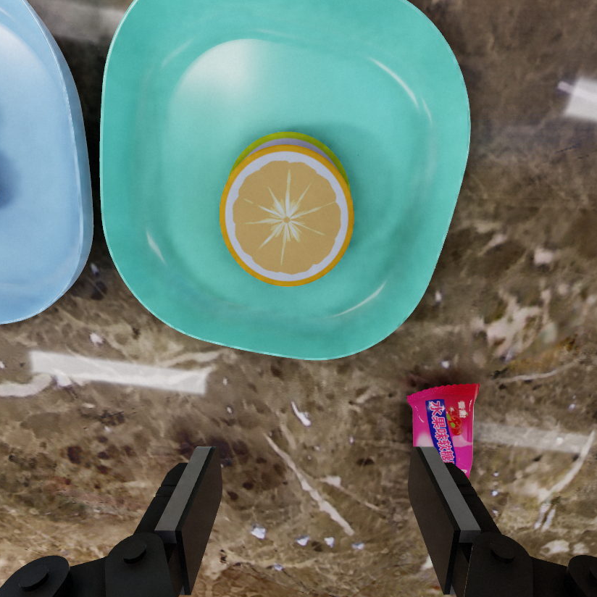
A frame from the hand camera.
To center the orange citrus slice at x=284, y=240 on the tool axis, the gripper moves 0.012 meters to the left and 0.074 meters up.
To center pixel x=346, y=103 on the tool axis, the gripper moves 0.013 meters to the right and 0.125 meters up.
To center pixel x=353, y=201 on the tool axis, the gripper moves 0.017 meters to the right and 0.089 meters up.
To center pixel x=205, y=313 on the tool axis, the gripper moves 0.050 meters to the left and 0.040 meters up.
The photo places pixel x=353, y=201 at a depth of 0.159 meters.
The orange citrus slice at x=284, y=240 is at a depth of 0.139 meters.
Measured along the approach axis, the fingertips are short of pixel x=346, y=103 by 0.063 meters.
